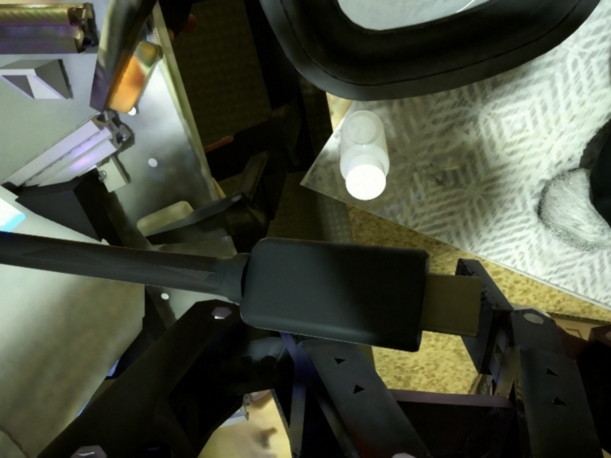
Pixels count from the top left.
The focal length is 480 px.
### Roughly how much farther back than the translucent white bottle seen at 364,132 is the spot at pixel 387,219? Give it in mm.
95 mm

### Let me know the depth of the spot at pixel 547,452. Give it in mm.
77 mm

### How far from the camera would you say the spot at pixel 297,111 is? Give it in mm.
1146 mm

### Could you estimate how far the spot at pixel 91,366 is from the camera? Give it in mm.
323 mm

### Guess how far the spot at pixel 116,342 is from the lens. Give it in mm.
356 mm

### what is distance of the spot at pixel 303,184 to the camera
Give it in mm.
414 mm

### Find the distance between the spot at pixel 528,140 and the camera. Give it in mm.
378 mm

